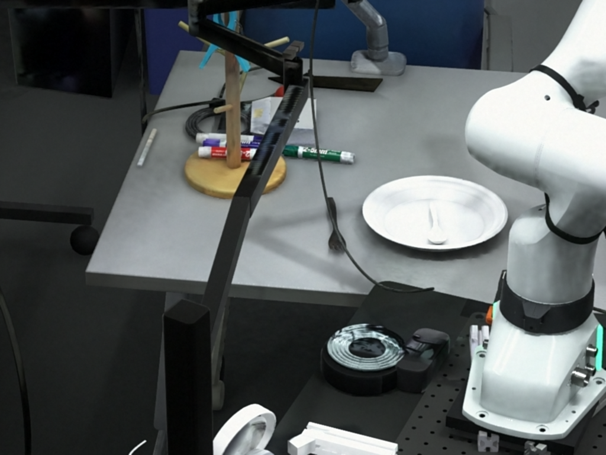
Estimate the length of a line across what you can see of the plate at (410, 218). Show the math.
Actual size ≈ 22.8 cm
Edge pixels: (362, 213), (507, 213)
Size in pixels = 507 - 362 = 145 px
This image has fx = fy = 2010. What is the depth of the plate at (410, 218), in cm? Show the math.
Distance = focal length · actual size / size in pixels = 2010 · 22.8 / 145 = 316.1 cm
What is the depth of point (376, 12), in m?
3.613
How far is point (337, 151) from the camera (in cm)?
334.5
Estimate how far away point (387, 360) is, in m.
2.702
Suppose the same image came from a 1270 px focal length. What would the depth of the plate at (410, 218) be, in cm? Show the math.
Distance = focal length · actual size / size in pixels = 1270 · 22.8 / 145 = 199.7 cm
